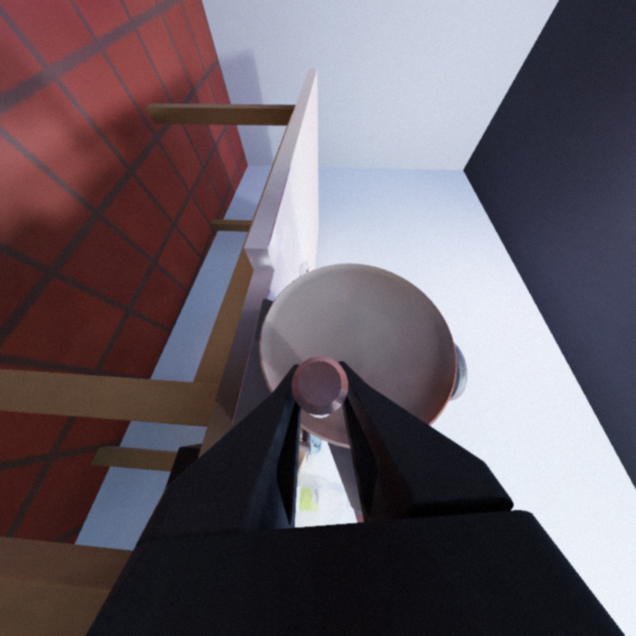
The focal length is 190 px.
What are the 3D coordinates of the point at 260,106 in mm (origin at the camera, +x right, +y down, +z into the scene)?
(-233, -858, 779)

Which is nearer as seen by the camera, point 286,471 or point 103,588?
point 286,471

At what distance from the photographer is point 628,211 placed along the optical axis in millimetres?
730

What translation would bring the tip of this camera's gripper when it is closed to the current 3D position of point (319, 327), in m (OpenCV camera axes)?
(0.000, -0.023, 0.052)

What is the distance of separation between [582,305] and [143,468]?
1.86 meters

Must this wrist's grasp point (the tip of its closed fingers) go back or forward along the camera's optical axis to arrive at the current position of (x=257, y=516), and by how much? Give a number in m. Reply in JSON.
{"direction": "back", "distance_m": 0.075}

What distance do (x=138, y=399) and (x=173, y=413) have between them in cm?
5.4

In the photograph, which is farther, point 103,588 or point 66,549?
point 66,549

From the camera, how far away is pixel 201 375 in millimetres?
277

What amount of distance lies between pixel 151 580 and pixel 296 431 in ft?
0.21

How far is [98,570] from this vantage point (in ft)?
0.55

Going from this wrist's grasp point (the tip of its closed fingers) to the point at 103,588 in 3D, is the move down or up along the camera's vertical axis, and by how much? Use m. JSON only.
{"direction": "down", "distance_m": 0.183}

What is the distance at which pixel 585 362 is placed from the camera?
827 millimetres

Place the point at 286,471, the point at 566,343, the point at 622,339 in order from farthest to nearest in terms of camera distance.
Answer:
the point at 566,343, the point at 622,339, the point at 286,471

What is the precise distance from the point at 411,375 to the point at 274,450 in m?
0.13

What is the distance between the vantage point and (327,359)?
8.0cm

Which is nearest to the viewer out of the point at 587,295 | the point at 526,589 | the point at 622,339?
the point at 526,589

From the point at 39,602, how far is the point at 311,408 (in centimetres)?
29.4

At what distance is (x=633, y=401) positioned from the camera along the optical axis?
0.69m

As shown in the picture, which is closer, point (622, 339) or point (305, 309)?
point (305, 309)

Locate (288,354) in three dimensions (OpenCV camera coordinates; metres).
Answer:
(-0.024, 0.029, 0.156)

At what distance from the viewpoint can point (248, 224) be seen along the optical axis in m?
1.24

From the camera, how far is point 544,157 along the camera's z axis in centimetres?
103.3

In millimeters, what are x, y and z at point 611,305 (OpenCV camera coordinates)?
(1163, -51, 762)

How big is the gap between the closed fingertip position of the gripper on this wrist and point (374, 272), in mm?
126

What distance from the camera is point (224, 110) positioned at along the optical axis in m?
0.78

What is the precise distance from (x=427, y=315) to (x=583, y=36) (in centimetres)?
187.9
